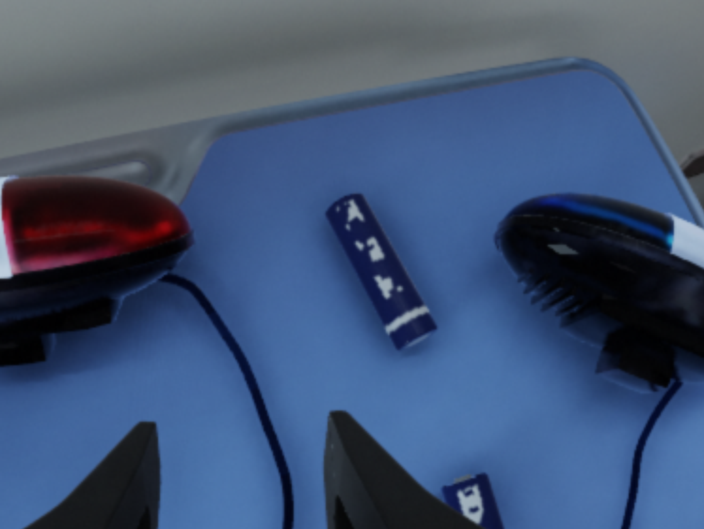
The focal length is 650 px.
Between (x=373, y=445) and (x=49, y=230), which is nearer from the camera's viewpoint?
(x=373, y=445)

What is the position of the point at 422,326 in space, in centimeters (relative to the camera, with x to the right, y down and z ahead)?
(2.0, 1.8, 18.7)

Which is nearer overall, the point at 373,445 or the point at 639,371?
the point at 373,445

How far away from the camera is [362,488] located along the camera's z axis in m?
0.08

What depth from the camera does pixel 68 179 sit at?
15.5cm

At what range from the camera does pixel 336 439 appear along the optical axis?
0.10 metres

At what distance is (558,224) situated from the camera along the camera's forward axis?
0.17m

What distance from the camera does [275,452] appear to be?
17.6cm

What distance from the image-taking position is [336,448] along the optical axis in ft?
0.33

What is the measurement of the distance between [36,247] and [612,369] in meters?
0.16

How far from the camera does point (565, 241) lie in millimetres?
171

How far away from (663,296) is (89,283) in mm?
150

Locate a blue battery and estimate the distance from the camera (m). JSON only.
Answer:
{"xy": [379, 287], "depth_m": 0.191}

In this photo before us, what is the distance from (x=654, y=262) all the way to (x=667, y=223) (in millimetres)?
15

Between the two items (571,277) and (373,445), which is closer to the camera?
(373,445)

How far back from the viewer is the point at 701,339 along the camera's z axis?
0.17 metres

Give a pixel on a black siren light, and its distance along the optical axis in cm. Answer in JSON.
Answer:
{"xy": [592, 277], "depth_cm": 17.0}

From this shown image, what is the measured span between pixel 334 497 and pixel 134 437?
33 millimetres

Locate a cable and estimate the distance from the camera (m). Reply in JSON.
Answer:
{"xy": [281, 465], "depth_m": 0.174}

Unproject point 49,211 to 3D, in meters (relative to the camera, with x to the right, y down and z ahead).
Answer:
(-0.072, -0.011, 0.143)
